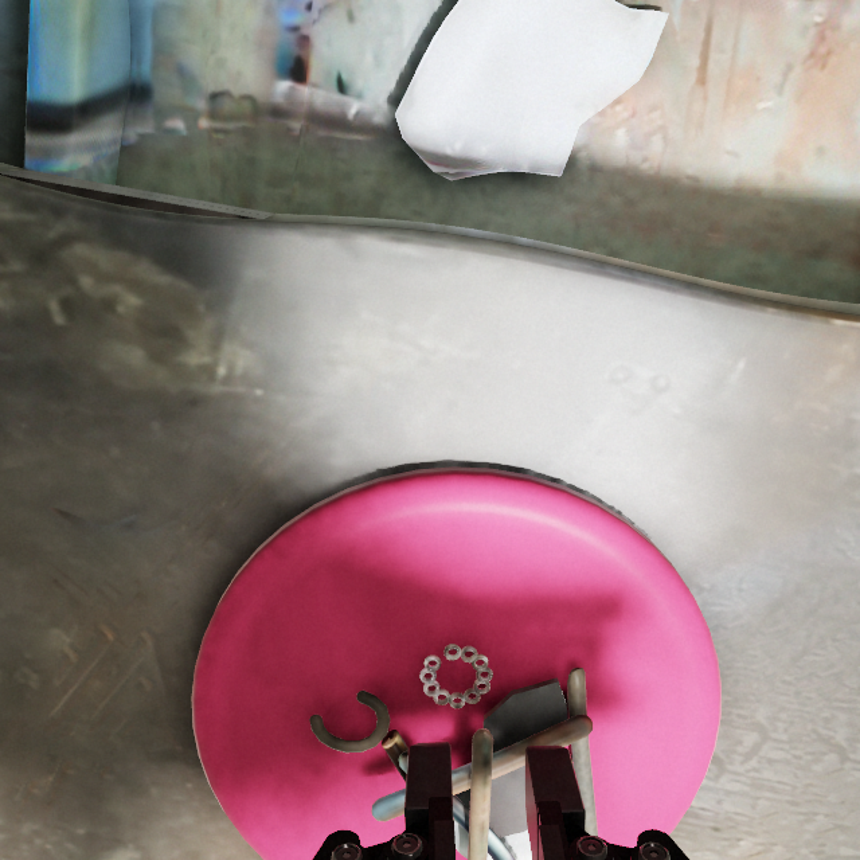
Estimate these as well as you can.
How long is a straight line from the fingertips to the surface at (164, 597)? About 83 millimetres
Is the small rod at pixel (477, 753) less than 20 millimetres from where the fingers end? Yes
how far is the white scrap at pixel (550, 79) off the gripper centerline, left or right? Right by 22 millimetres
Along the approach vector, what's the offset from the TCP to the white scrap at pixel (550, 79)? About 111 millimetres
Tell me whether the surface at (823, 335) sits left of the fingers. No
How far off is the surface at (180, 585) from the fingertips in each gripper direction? Left by 69 millimetres; up by 23 millimetres; forward by 34 millimetres
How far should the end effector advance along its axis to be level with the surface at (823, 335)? About 35 millimetres
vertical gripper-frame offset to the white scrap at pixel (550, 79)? Up by 136 millimetres
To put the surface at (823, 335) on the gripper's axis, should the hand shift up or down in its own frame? Up
